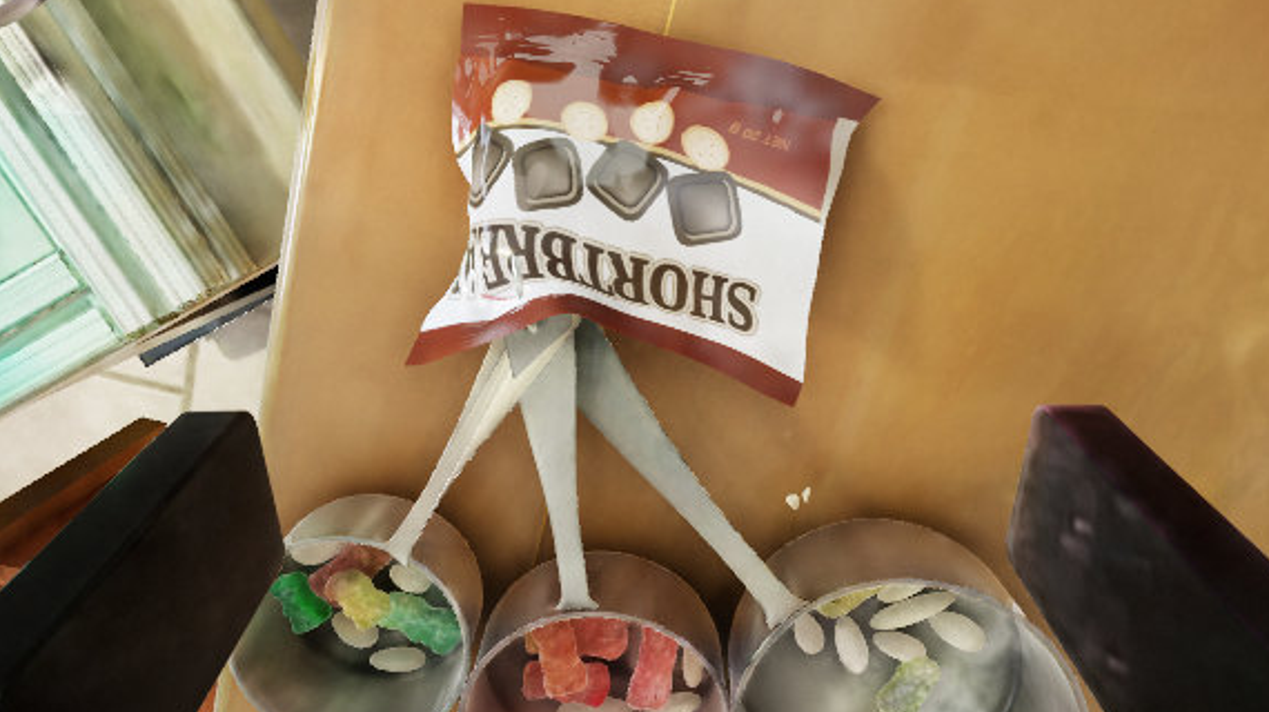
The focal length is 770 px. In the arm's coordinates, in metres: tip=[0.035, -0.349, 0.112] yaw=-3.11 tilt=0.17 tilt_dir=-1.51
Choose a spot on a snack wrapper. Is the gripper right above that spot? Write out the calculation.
Snack wrapper: pixel (628, 214)
Going straight down, the gripper lands at: (644, 297)
Gap right in the picture ≈ -0.003 m
Gap up in the picture ≈ 0.018 m
Picture right, in the arm's axes = (cos(yaw), sin(yaw)) = (cos(-3.11), sin(-3.11)) = (-1.000, -0.032)
Picture up, in the arm's axes = (-sin(yaw), cos(yaw)) = (0.032, -1.000)
Move = gap right × picture right + gap up × picture up = -0.003 × (-1.000, -0.032) + 0.018 × (0.032, -1.000) = (0.004, -0.018) m
Goal = tip + move = (0.035, -0.349) + (0.004, -0.018) = (0.039, -0.367) m
Length of the move = √(0.004² + (-0.018)²) = 0.018 m
Lined up (within 0.02 m)? 0.018 < 0.02, so yes
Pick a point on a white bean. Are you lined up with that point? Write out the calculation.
White bean: pixel (962, 637)
Going straight down, the gripper lands at: (644, 297)
Gap right in the picture ≈ 0.086 m
Gap up in the picture ≈ -0.101 m
Picture right, in the arm's axes = (cos(yaw), sin(yaw)) = (cos(-3.11), sin(-3.11)) = (-1.000, -0.032)
Picture up, in the arm's axes = (-sin(yaw), cos(yaw)) = (0.032, -1.000)
Move = gap right × picture right + gap up × picture up = 0.086 × (-1.000, -0.032) + (-0.101) × (0.032, -1.000) = (-0.089, 0.098) m
Goal = tip + move = (0.035, -0.349) + (-0.089, 0.098) = (-0.054, -0.251) m
Length of the move = √((-0.089)² + 0.098²) = 0.132 m
Lined up (within 0.02 m)? 0.132 ≥ 0.02, so no
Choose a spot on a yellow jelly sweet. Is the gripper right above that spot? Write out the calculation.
Yellow jelly sweet: pixel (346, 590)
Going straight down, the gripper lands at: (644, 297)
Gap right in the picture ≈ -0.081 m
Gap up in the picture ≈ -0.085 m
Picture right, in the arm's axes = (cos(yaw), sin(yaw)) = (cos(-3.11), sin(-3.11)) = (-1.000, -0.032)
Picture up, in the arm's axes = (-sin(yaw), cos(yaw)) = (0.032, -1.000)
Move = gap right × picture right + gap up × picture up = -0.081 × (-1.000, -0.032) + (-0.085) × (0.032, -1.000) = (0.078, 0.088) m
Goal = tip + move = (0.035, -0.349) + (0.078, 0.088) = (0.113, -0.261) m
Length of the move = √(0.078² + 0.088²) = 0.118 m
Lined up (within 0.02 m)? 0.118 ≥ 0.02, so no
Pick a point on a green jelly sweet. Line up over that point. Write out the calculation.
Green jelly sweet: pixel (408, 615)
Going straight down, the gripper lands at: (644, 297)
Gap right in the picture ≈ -0.066 m
Gap up in the picture ≈ -0.097 m
Picture right, in the arm's axes = (cos(yaw), sin(yaw)) = (cos(-3.11), sin(-3.11)) = (-1.000, -0.032)
Picture up, in the arm's axes = (-sin(yaw), cos(yaw)) = (0.032, -1.000)
Move = gap right × picture right + gap up × picture up = -0.066 × (-1.000, -0.032) + (-0.097) × (0.032, -1.000) = (0.063, 0.099) m
Goal = tip + move = (0.035, -0.349) + (0.063, 0.099) = (0.098, -0.250) m
Length of the move = √(0.063² + 0.099²) = 0.117 m
Already lined up (within 0.02 m)? 0.117 ≥ 0.02, so no
